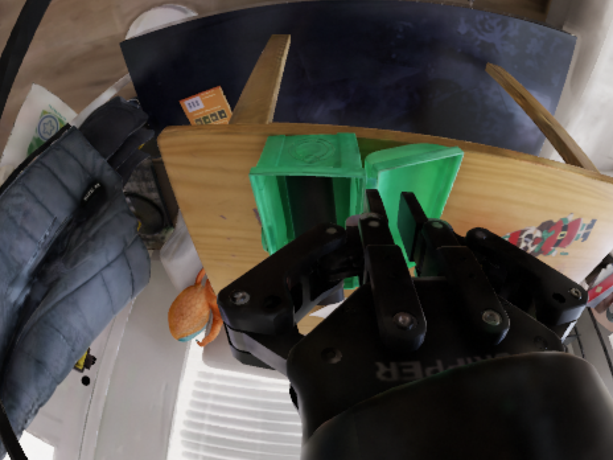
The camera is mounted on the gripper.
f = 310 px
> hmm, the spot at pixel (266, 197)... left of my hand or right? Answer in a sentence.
To grasp the spot at pixel (266, 197), the jaws have to slide left.
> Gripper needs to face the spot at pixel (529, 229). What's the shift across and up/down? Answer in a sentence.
Relative to where the gripper currently aims, the spot at pixel (529, 229) lies 205 mm right and 79 mm down.
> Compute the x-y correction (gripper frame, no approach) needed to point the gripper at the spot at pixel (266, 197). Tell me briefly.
Go 79 mm left and 18 mm down.
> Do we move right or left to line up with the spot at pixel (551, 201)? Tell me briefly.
The spot at pixel (551, 201) lies to the gripper's right.
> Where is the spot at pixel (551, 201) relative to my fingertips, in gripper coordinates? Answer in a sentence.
It's 213 mm right, 35 mm down and 108 mm forward in the gripper's frame.
